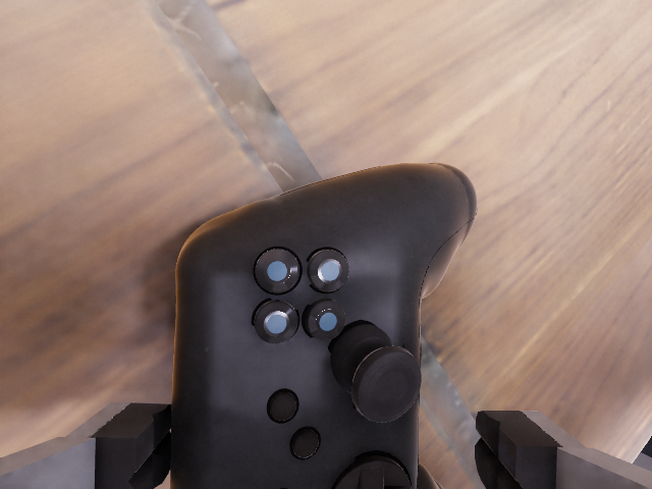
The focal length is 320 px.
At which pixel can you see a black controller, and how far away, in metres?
(304,290), 0.077 metres

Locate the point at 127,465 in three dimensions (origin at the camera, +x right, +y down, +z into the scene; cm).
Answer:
(-4.0, 4.5, 6.6)

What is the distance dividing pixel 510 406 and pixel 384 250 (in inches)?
5.11

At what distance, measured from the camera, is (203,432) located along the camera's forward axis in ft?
0.230

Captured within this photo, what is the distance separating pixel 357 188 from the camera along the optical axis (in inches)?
3.52

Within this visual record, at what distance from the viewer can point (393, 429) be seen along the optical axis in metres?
0.084

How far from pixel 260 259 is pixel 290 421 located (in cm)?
3.8

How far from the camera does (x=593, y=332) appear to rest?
0.174m

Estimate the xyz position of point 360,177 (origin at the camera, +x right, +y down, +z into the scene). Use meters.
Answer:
(0.010, -0.019, 0.094)

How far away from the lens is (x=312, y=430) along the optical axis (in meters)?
0.076

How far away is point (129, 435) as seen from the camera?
0.067 m

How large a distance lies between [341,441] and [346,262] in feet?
0.145

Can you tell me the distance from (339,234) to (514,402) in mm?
141

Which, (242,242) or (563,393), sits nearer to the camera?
(242,242)

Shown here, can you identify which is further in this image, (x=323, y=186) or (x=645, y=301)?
(x=645, y=301)

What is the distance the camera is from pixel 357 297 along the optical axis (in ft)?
0.268

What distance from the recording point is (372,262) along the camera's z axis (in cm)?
8.2
